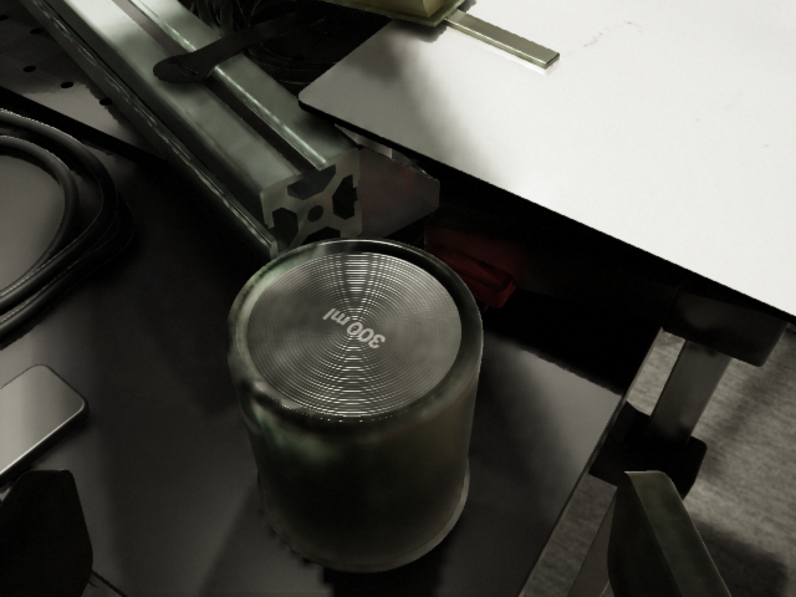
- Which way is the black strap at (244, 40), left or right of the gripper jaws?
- Left
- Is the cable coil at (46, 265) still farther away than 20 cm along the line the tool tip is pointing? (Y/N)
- N
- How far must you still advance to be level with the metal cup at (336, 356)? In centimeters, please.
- 4.1 cm
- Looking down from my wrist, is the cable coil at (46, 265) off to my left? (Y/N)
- Y
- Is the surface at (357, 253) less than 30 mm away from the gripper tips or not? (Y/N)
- N
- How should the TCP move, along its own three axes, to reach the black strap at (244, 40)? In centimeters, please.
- 5.2 cm to the left, 4.9 cm up, 20.2 cm forward
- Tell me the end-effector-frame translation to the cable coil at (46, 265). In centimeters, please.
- 11.7 cm to the left, 2.1 cm down, 14.0 cm forward
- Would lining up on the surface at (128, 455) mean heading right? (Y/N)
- N
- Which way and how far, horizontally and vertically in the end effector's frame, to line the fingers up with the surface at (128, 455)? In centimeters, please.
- 7.4 cm to the left, 5.9 cm down
